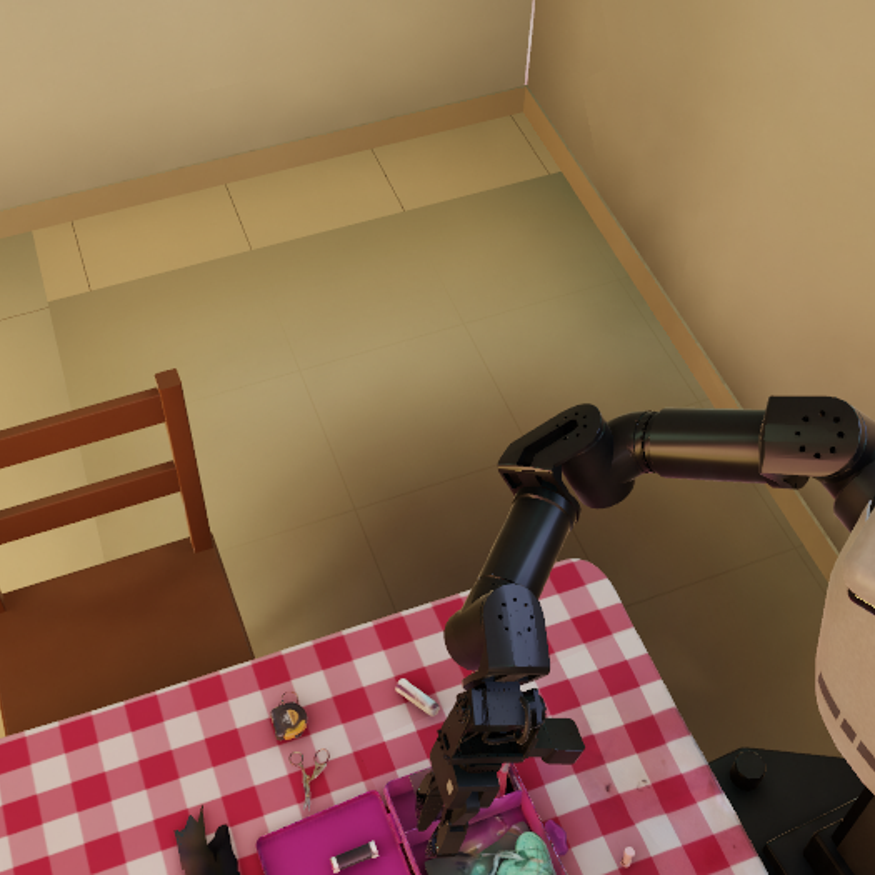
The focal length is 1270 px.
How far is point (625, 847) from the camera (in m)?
1.641
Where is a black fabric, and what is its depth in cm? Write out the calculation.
Position in the image: (189, 852)
Edges: (178, 848), (229, 838)
Apparent size = √((229 - 178)² + (848 - 838)²) = 52 px
Real size ≈ 6.7 cm
Depth = focal length × real size / apparent size = 1270 × 6.7 / 52 = 163.6 cm
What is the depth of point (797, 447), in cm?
134.4
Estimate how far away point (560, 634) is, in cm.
184.2
